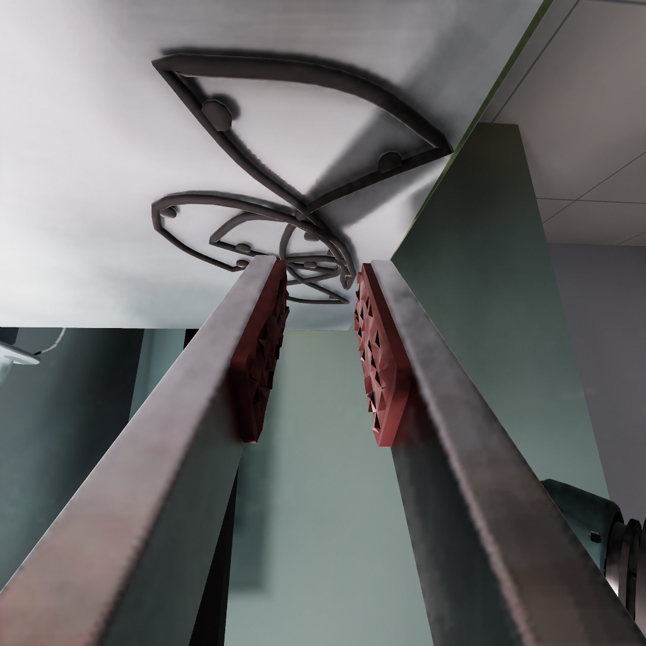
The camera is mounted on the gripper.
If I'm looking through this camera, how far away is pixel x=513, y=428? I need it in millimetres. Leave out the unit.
607

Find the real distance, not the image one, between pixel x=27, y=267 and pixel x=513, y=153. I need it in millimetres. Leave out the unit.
1092

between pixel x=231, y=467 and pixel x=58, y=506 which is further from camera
pixel x=58, y=506

